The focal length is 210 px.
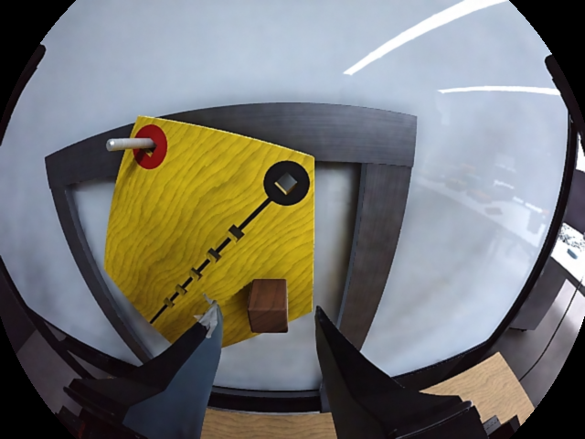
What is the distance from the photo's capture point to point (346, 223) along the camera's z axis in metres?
0.134

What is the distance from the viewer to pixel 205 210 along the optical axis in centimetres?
10.2

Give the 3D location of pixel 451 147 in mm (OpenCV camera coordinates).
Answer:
(111, -50, 114)

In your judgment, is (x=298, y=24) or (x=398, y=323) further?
(x=398, y=323)

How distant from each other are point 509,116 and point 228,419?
421 millimetres

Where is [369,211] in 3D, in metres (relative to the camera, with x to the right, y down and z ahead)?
(0.045, -0.005, 0.118)

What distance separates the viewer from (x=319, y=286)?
15.4 cm

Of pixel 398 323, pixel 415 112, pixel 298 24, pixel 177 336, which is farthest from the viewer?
pixel 398 323

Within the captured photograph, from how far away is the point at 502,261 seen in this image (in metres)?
0.161

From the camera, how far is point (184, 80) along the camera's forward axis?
0.309 feet

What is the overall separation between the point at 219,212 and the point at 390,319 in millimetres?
183

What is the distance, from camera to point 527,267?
0.576 feet

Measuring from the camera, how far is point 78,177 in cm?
9.9

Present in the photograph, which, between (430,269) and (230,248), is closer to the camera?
(230,248)

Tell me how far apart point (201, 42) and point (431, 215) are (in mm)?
192

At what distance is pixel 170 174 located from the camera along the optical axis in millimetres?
95

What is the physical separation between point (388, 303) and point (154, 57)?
261 millimetres

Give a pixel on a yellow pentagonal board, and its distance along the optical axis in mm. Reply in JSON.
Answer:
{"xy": [189, 187], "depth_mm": 98}
